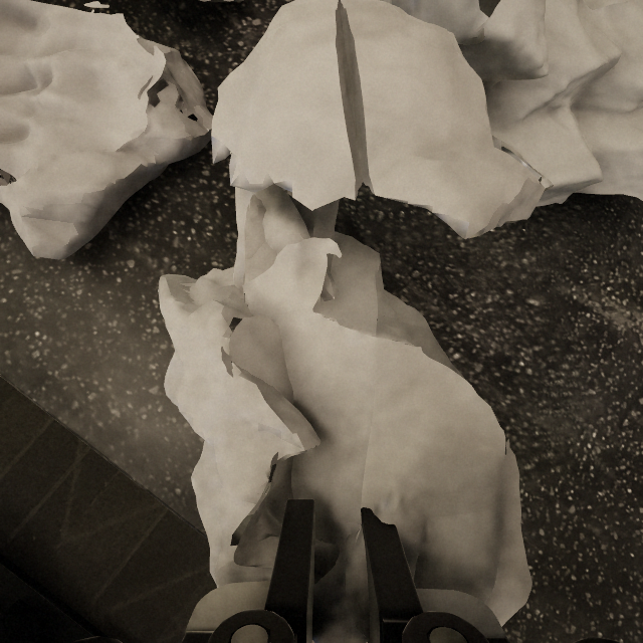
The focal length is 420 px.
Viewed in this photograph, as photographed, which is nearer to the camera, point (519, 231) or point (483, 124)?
point (483, 124)

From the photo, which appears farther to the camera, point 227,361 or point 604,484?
point 604,484

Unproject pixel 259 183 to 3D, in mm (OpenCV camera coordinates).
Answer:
(-14, -32, 98)

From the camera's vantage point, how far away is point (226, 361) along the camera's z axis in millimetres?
96

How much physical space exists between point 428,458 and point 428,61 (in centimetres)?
9.1

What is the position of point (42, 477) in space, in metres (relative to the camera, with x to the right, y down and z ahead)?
(-0.633, 0.355, 0.945)

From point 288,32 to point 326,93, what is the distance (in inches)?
0.83

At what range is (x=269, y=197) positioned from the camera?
12.5 cm

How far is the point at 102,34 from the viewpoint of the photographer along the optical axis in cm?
17.6

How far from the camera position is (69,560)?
3.035 feet

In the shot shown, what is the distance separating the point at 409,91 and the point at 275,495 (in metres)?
0.103

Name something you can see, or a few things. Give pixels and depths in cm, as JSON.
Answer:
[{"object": "white tissue", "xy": [309, 393], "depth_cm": 11.1}]

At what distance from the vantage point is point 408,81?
0.091 m

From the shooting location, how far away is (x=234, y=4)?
0.214 metres

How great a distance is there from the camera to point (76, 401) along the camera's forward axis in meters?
0.177

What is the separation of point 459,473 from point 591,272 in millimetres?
169

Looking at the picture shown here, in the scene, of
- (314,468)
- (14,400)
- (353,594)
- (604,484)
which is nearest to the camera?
(353,594)

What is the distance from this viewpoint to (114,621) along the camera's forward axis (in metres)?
0.916
